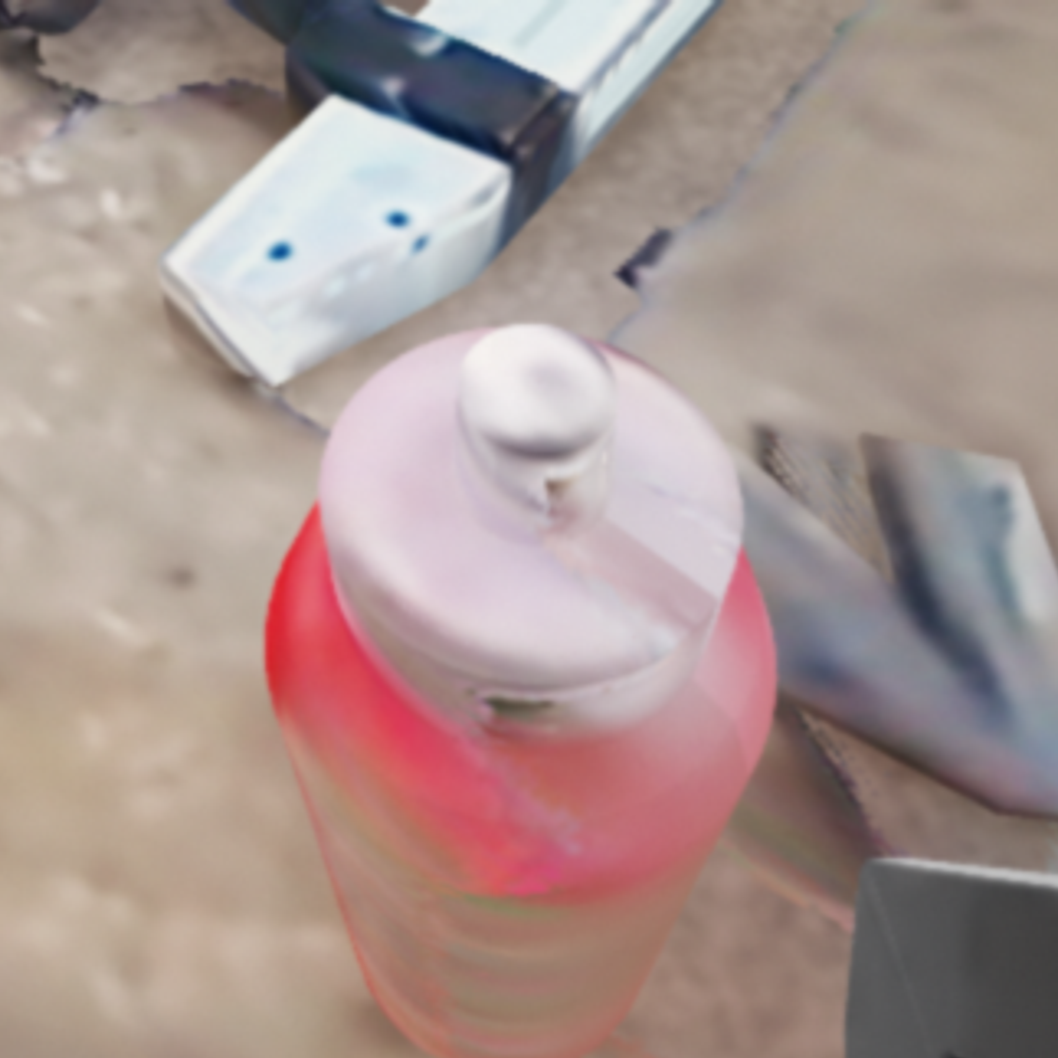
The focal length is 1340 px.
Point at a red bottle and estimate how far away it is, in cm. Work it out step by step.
Pixel: (545, 915)
Opposite edges: (288, 750), (772, 640)
Apparent size = sqrt((772 - 288)**2 + (750 - 640)**2) = 496 px
Real size ~ 5.6 cm
Depth = focal length * real size / apparent size = 1340 * 5.6 / 496 = 15.1 cm
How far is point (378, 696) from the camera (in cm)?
14.2
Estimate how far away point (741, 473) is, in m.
0.332
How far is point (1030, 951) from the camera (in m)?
0.064
